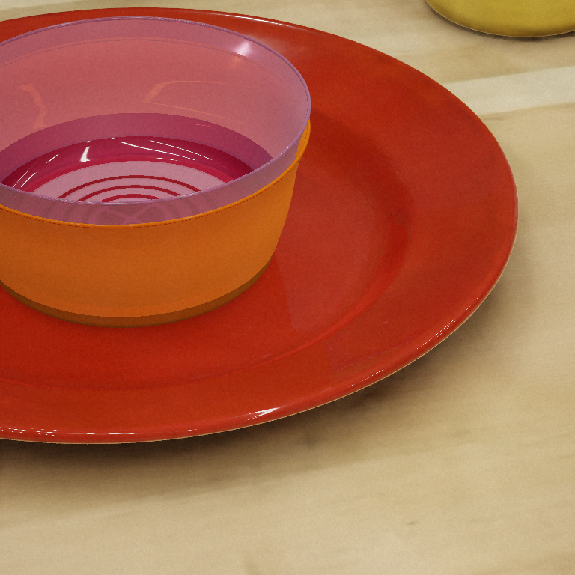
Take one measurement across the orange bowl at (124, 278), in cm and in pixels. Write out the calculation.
Actual span ≈ 9.4 cm
Opposite edges: (3, 287), (289, 206)
Apparent span = √((289 - 3)² + (287 - 206)²) = 297 px
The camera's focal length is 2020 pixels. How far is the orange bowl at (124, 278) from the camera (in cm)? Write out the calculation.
Depth = focal length · actual span / apparent span = 2020 · 9.4 / 297 = 63.9 cm
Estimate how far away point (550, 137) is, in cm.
75.1
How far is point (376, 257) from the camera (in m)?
0.671
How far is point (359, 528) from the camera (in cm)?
57.0
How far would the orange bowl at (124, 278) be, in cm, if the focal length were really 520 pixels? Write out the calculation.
Depth = focal length · actual span / apparent span = 520 · 9.4 / 297 = 16.5 cm
